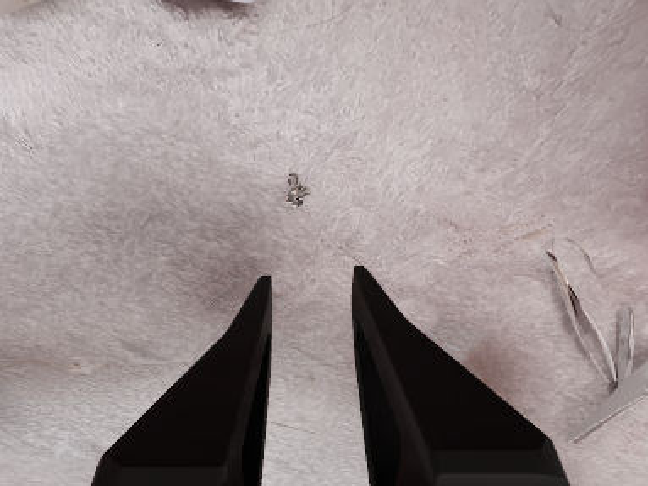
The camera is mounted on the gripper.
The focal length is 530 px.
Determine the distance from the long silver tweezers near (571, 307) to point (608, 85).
It's about 3.7 inches.
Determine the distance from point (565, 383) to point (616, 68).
It's about 6.2 inches.
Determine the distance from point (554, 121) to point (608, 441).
It's about 7.6 inches.
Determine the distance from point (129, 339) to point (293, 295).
It's about 3.0 inches.
